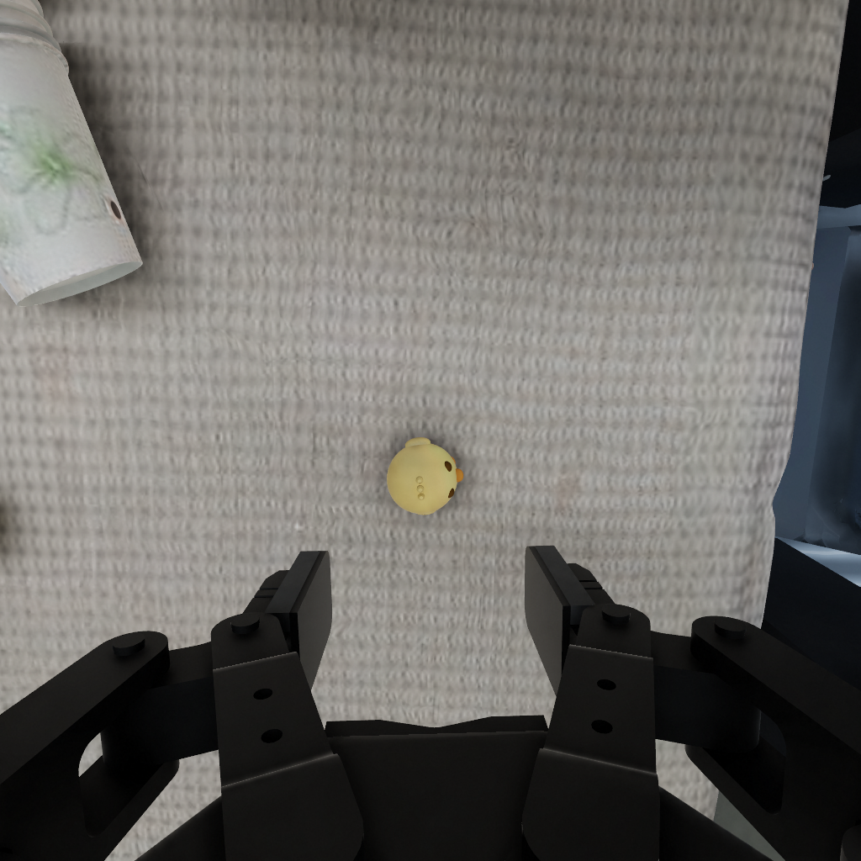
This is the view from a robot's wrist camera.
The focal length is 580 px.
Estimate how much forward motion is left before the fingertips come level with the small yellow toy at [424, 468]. 11.2 cm
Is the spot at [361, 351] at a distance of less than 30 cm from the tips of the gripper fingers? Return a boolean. True
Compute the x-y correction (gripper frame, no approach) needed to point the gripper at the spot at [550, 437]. 6.4 cm to the right, then 1.4 cm up
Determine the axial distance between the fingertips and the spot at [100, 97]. 14.2 cm
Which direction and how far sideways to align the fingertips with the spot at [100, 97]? 14.5 cm to the left
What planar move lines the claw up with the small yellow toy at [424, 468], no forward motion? 0.0 cm to the left, then 0.6 cm up
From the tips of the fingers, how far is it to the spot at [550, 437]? 15.9 cm
